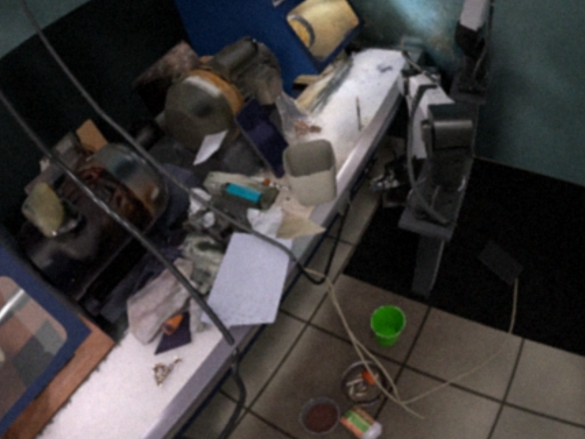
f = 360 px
Seen from the camera, the blue machine cabinet located at (329,15) lies at a depth of 81 cm.
The estimated depth of the spot at pixel (145,197) from the camera is 56 cm.
Compared with the white paper sheet located at (247,301), the spot at pixel (175,63) is farther from the lens by 28 cm.
The image puts the spot at pixel (408,44) at a depth of 103 cm.
From where the picture was taken, the rag located at (156,299) is about 58 cm away.
The distance from the camera to the gray electric motor located at (201,116) is 65 cm.
